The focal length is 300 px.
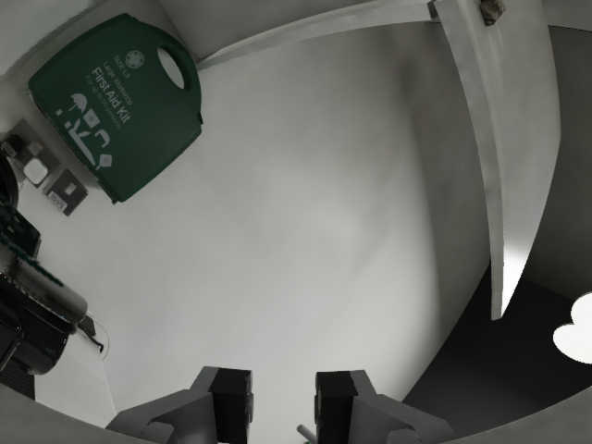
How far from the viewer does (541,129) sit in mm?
454

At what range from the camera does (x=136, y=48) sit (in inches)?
18.34

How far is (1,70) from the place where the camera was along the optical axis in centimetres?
31.1

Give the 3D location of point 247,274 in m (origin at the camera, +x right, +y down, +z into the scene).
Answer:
(-0.160, 0.173, 0.968)

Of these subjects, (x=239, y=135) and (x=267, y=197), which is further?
(x=267, y=197)

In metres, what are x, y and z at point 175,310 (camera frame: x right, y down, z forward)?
(-0.366, 0.268, 0.830)

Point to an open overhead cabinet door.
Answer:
(516,175)

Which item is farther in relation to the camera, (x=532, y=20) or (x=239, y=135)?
(x=239, y=135)

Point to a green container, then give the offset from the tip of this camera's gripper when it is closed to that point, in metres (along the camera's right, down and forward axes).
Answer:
[142, 135], offset (-0.309, -0.229, 0.455)

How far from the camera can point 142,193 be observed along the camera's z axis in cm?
67.5

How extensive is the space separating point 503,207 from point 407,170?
1.135 metres

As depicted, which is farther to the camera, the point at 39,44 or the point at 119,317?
the point at 119,317

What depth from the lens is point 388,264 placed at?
5.136ft

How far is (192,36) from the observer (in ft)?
1.863

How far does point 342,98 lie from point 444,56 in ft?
3.027

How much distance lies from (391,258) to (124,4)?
1595 mm

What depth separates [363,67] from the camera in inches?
39.86

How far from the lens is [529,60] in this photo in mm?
357

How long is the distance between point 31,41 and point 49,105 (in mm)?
146
